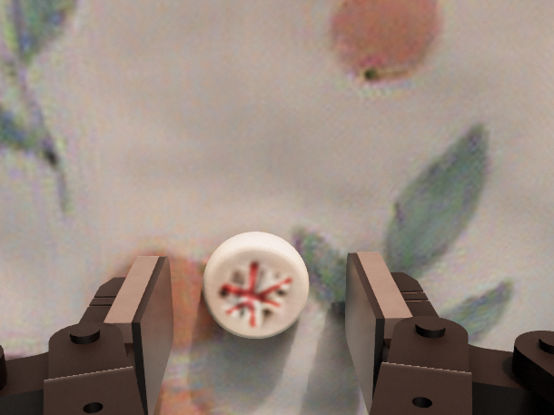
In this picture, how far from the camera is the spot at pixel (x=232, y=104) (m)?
0.153m.
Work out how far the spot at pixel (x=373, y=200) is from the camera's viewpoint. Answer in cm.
15.9cm.
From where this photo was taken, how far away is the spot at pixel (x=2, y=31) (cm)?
14.8cm.
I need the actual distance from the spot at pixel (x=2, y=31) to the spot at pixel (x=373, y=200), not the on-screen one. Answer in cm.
8.8cm.
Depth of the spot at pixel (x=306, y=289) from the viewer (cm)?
15.7cm.
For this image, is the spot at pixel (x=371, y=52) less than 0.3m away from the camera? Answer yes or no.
Yes.
